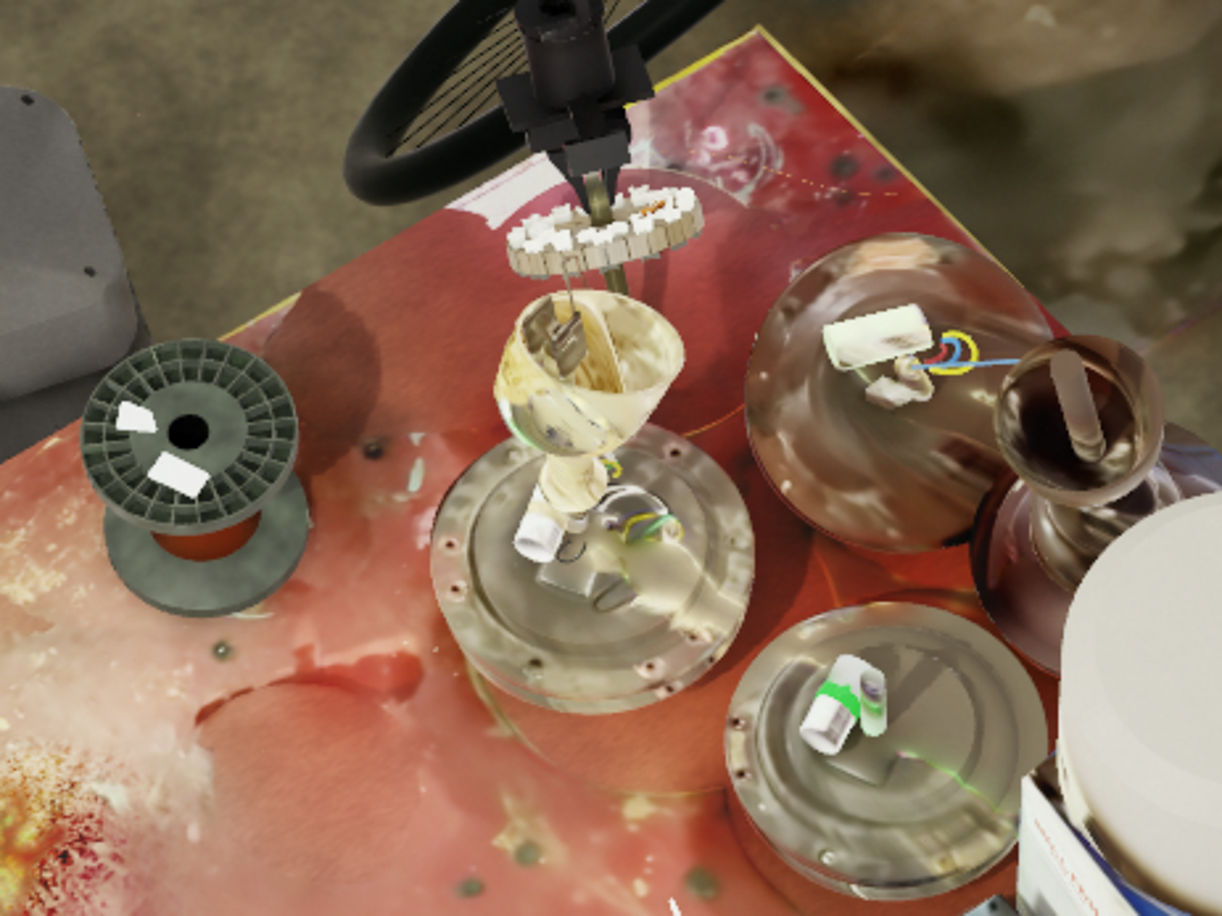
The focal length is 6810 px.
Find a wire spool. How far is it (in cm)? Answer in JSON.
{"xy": [196, 415], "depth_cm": 464.0}
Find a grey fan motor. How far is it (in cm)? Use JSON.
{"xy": [853, 700], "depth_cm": 454.8}
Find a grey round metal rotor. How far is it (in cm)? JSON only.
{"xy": [632, 228], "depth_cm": 473.5}
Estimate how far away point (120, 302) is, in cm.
564.9
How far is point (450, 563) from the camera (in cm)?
464.6
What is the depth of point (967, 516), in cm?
469.4
